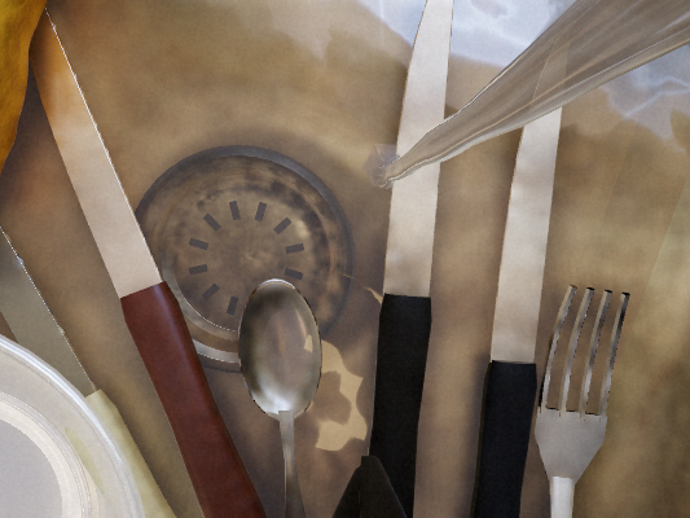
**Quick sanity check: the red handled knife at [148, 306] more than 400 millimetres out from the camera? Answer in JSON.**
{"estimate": false}

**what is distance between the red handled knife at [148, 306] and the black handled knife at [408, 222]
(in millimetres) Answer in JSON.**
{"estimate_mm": 81}

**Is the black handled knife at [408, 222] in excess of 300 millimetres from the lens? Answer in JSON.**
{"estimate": false}

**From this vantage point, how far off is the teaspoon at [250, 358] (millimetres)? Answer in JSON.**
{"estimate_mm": 170}

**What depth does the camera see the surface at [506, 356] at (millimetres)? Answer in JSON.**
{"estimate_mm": 166}

